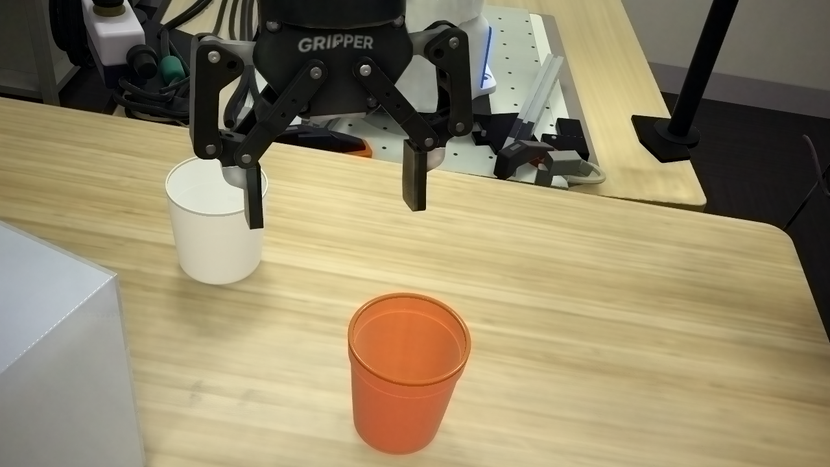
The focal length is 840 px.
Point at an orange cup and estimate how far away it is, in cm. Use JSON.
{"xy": [394, 383], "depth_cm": 48.3}
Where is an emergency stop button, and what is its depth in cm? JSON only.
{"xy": [112, 20], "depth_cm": 95.8}
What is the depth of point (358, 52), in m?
0.429
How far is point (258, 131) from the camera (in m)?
0.428
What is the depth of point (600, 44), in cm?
125.2
